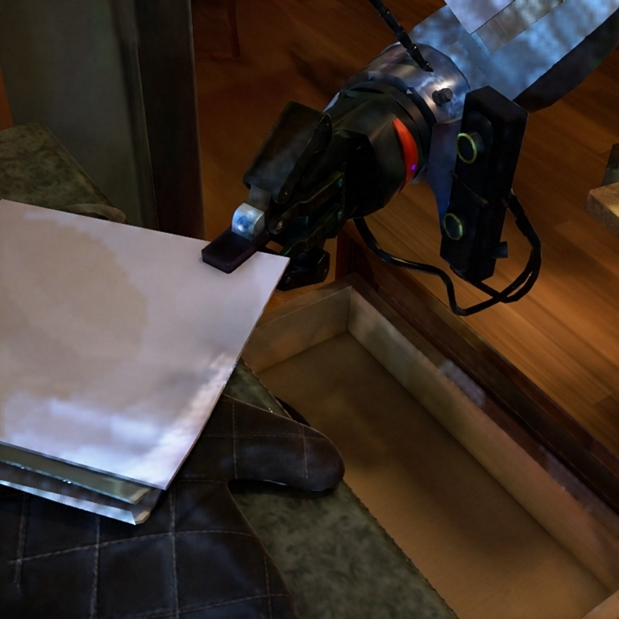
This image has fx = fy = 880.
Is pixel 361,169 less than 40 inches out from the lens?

yes

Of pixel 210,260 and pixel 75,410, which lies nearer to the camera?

It looks like pixel 75,410 is nearer.

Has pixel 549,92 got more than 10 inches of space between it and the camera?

yes

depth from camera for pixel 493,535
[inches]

It's roughly 31.5 inches from the lens.

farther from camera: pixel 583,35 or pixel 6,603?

The more distant is pixel 583,35.

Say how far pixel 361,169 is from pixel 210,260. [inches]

Roughly 5.0 inches.

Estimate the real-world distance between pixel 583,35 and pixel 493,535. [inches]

Around 17.9 inches, point to point.

